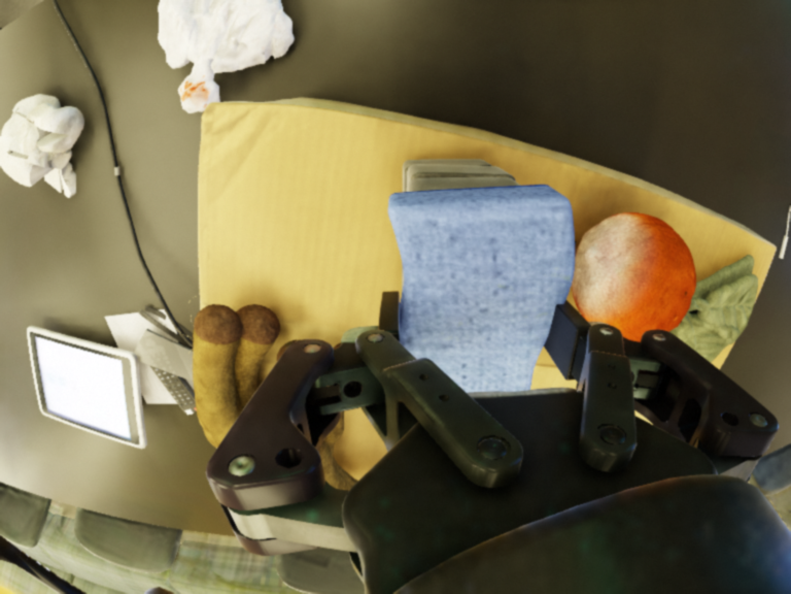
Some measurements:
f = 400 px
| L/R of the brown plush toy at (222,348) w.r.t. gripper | left |
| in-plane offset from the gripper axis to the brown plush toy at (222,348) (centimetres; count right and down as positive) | -13.9, 5.2 |
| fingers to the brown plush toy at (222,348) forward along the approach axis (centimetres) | 4.8 |
